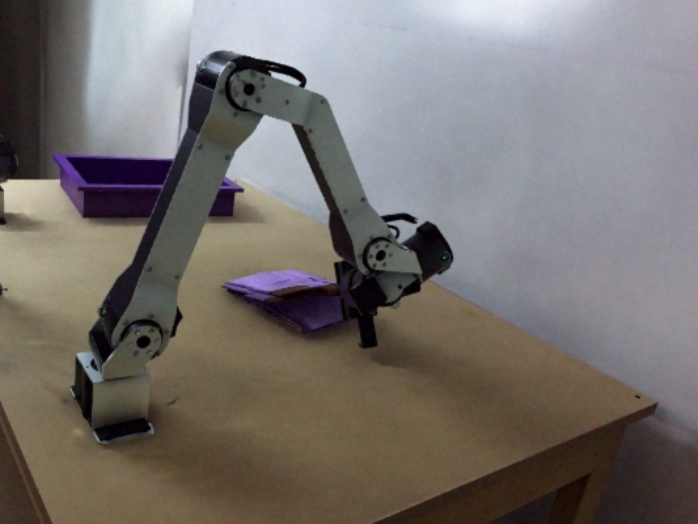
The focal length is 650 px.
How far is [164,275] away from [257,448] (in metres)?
0.201

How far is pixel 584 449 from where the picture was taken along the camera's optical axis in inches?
34.59

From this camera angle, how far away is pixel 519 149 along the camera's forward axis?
110.7 cm

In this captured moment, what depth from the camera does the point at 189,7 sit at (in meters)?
1.937

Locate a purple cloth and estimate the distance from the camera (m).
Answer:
(278, 296), 0.948 m

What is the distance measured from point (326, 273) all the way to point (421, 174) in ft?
0.913

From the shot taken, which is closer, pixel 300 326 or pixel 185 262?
pixel 185 262

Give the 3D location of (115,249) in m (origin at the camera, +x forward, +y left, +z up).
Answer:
(1.133, 0.410, 0.022)

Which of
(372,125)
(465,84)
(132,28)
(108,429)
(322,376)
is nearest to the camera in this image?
(108,429)

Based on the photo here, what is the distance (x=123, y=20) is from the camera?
2312 millimetres

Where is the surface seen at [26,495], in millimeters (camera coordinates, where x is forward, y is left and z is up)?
(1335, 670, -486)

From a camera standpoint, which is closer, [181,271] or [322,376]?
[181,271]

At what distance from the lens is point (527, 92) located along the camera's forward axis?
42.74 inches

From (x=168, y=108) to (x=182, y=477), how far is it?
5.607 ft

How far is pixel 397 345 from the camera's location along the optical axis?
95.6 cm

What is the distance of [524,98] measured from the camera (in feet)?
3.578

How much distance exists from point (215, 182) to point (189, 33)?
58.82 inches

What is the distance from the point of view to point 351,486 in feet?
2.092
